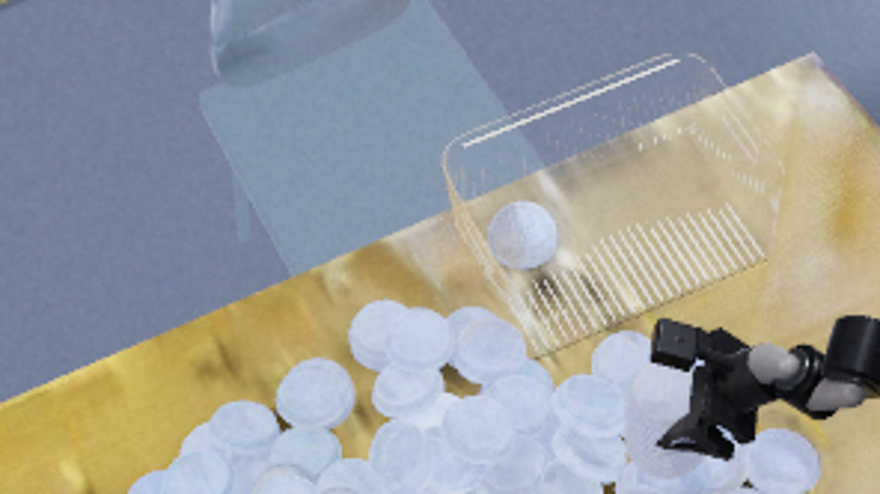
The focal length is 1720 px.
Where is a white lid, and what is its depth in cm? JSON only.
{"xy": [417, 397], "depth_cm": 195.8}
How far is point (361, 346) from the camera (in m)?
2.014
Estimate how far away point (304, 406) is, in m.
1.939
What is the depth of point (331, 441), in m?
1.923
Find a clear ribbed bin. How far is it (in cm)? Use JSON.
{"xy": [631, 263], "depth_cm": 193.3}
